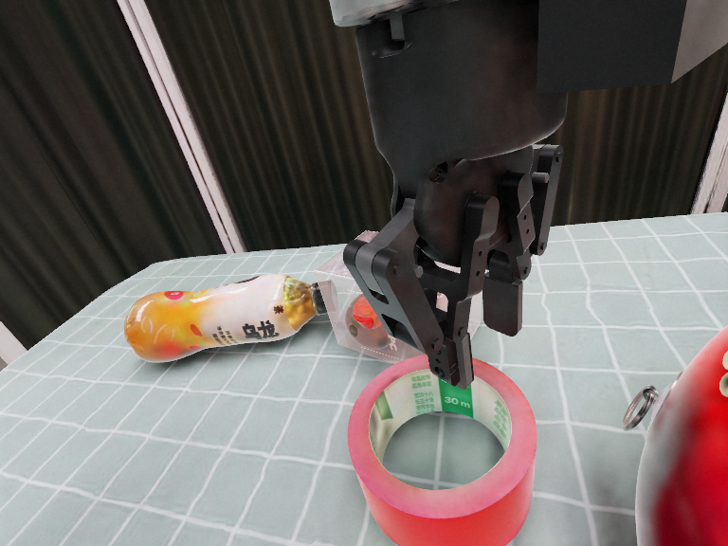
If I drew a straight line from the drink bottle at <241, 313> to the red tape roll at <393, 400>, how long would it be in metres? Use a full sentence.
The straight-line distance between the drink bottle at <241, 313> and the red tape roll at <393, 400> is 0.166 m.

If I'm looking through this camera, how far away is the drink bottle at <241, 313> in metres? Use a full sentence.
The range from the camera to the drink bottle at <241, 313> is 0.337 m.

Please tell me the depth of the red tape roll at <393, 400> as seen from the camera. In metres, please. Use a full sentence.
From the lens, the red tape roll at <393, 400> is about 0.246 m away.

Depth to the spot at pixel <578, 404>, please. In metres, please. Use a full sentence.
From where the picture was taken, the spot at pixel <578, 404> is about 0.246 m away.

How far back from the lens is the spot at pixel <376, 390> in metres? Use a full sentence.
From where the picture was taken, the spot at pixel <376, 390> is about 0.237 m away.

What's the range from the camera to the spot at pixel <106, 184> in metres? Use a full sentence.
From the lens, the spot at pixel <106, 184> is about 0.681 m away.

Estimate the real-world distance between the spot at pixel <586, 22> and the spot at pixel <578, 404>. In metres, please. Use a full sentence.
The distance from the spot at pixel <586, 22> to the spot at pixel <578, 404> is 0.241 m.

